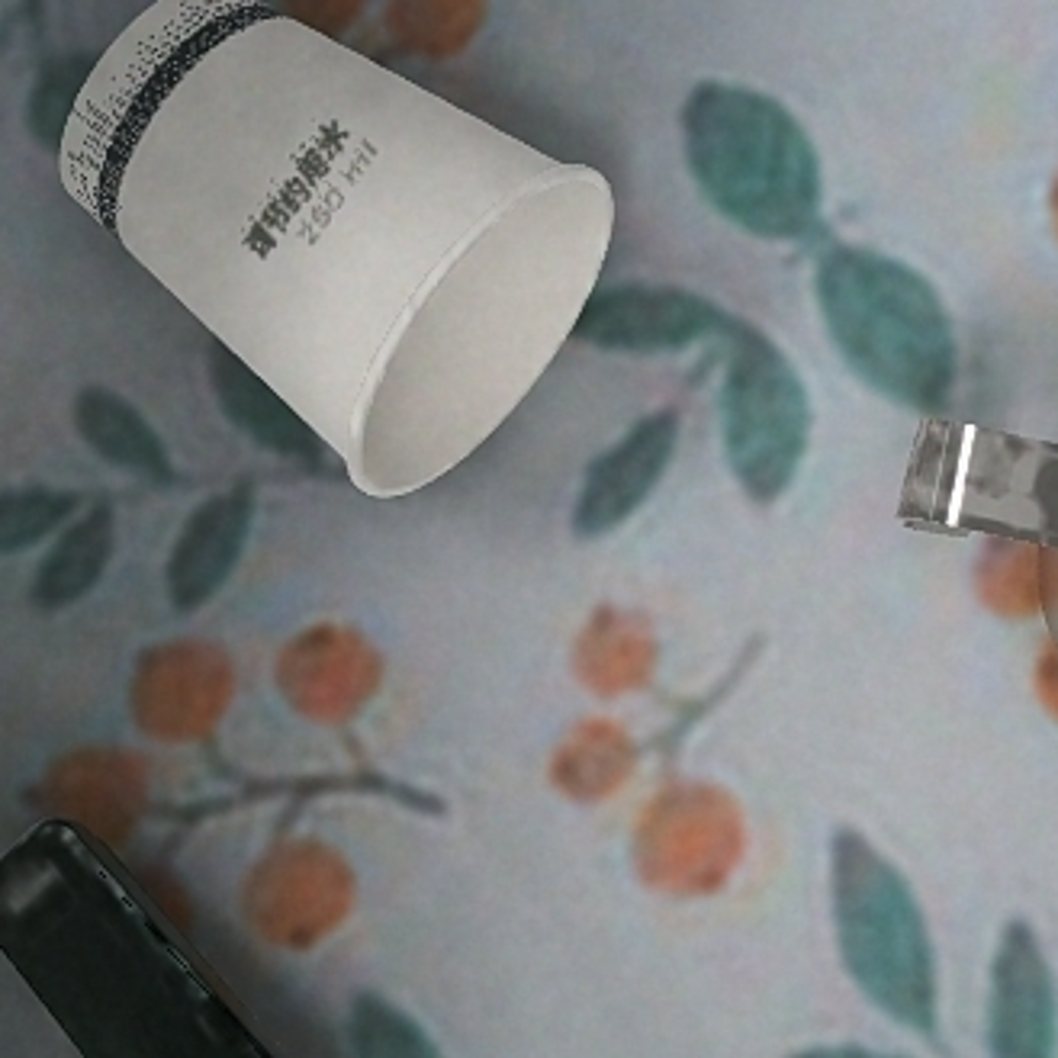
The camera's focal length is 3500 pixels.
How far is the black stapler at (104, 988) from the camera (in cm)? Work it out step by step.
True size ≈ 2.8 cm
Endpoints: (61, 1026), (176, 927)
Size in the image = sqrt((176 - 61)^2 + (1026 - 927)^2) = 152 px
Depth = focal length * true size / size in the image = 3500 * 2.8 / 152 = 64.5 cm
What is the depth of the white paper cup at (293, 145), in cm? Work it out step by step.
True size ≈ 10.6 cm
Endpoints: (154, 6), (533, 385)
Size in the image = sqrt((533 - 154)^2 + (385 - 6)^2) = 536 px
Depth = focal length * true size / size in the image = 3500 * 10.6 / 536 = 69.2 cm
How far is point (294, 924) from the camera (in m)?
0.69
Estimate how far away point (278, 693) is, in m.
0.70
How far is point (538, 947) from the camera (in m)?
0.69
